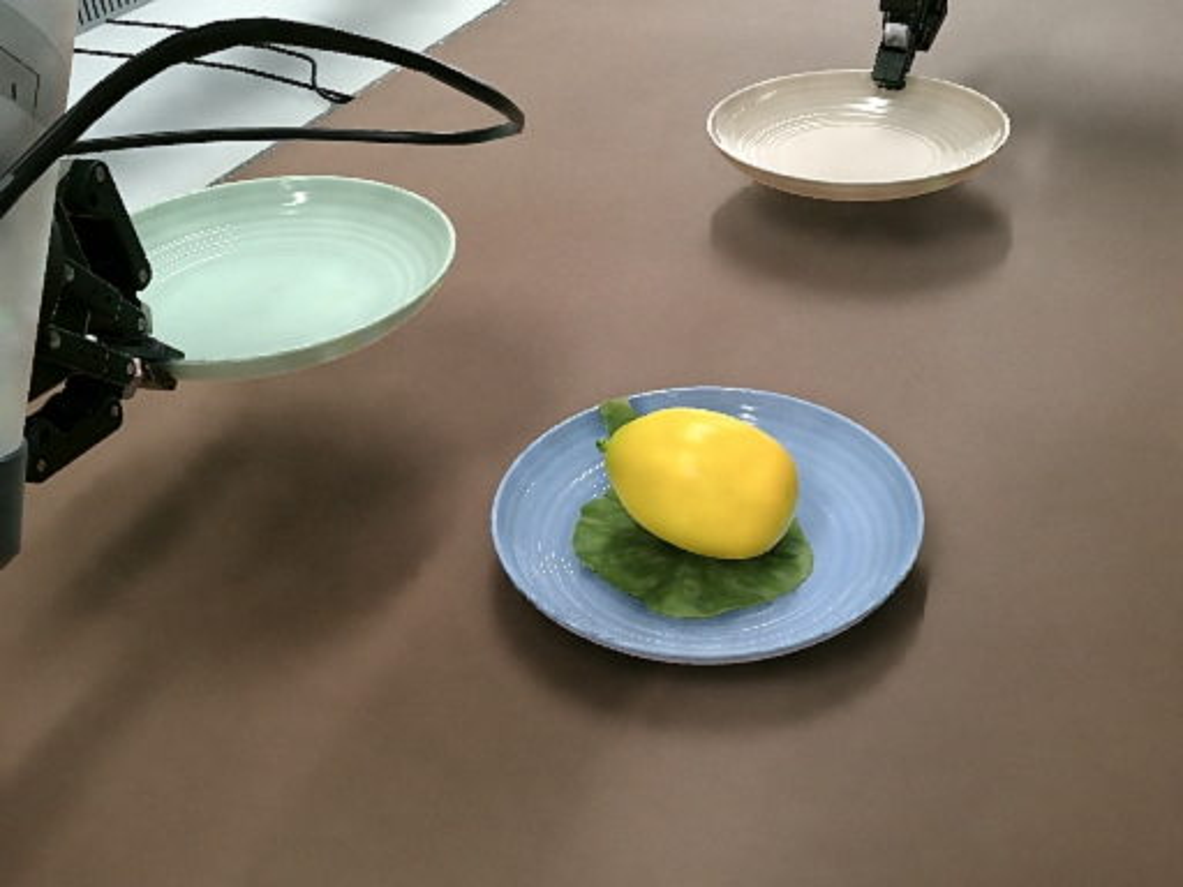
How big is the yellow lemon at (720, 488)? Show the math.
True span ≈ 8.9 cm
Opposite edges: (612, 434), (789, 523)
Span in pixels = sqrt((789 - 612)^2 + (523 - 434)^2) = 198 px
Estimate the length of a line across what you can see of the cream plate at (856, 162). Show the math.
True span ≈ 19.8 cm
Opposite edges: (709, 135), (1009, 135)
Span in pixels = 1009 - 709 = 300 px
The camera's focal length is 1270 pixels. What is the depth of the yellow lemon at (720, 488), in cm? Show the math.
Depth = focal length * true span / span in pixels = 1270 * 8.9 / 198 = 57.1 cm
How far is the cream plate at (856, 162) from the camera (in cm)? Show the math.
Depth = focal length * true span / span in pixels = 1270 * 19.8 / 300 = 83.8 cm
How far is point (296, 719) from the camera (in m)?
0.533
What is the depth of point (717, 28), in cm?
124.3
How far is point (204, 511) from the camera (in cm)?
65.6
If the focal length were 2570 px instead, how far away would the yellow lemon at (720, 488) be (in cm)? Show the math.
Depth = focal length * true span / span in pixels = 2570 * 8.9 / 198 = 115.5 cm
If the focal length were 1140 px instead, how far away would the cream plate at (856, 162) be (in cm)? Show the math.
Depth = focal length * true span / span in pixels = 1140 * 19.8 / 300 = 75.2 cm
